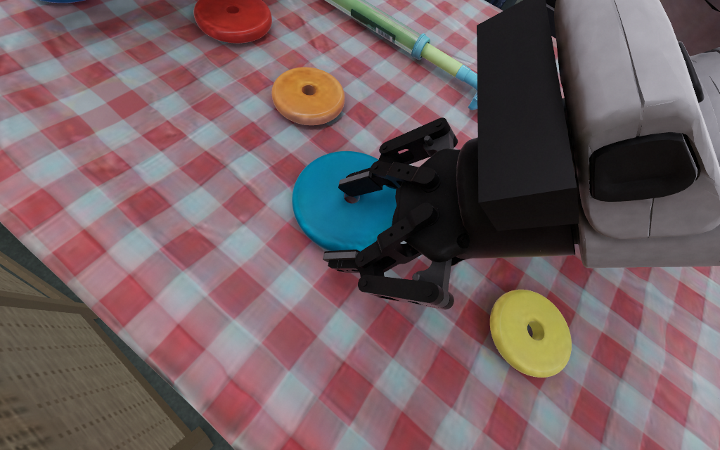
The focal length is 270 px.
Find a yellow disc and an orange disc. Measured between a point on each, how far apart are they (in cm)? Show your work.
Yellow disc: pixel (507, 309), depth ≈ 24.7 cm
Orange disc: pixel (318, 103), depth ≈ 31.3 cm
Offset in the image plane ≈ 28.8 cm
Depth offset = 31.3 − 24.7 = 6.6 cm
Distance = √(offset in the image plane² + depth offset²) = √(28.8² + 6.6²) = 29.5 cm
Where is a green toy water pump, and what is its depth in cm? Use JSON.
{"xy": [405, 37], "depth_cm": 37.5}
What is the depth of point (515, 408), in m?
0.230
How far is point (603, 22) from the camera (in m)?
0.074
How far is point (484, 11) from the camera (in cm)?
47.5
